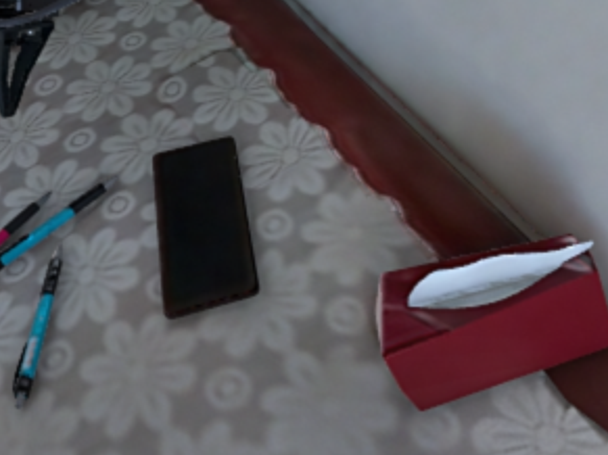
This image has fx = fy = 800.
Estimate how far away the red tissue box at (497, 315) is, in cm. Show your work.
Physical span ≈ 14.2 cm
Edge pixels: (380, 347), (603, 287)
Span in the image = √((603 - 380)² + (347 - 287)²) = 231 px
Distance = focal length · physical span / span in the image = 800 · 14.2 / 231 = 49.2 cm
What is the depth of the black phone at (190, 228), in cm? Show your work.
Physical span ≈ 7.5 cm
Edge pixels: (157, 234), (248, 219)
Span in the image = √((248 - 157)² + (234 - 219)²) = 92 px
Distance = focal length · physical span / span in the image = 800 · 7.5 / 92 = 65.2 cm
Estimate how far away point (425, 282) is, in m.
0.454
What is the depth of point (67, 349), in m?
0.600
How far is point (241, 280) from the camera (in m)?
0.602
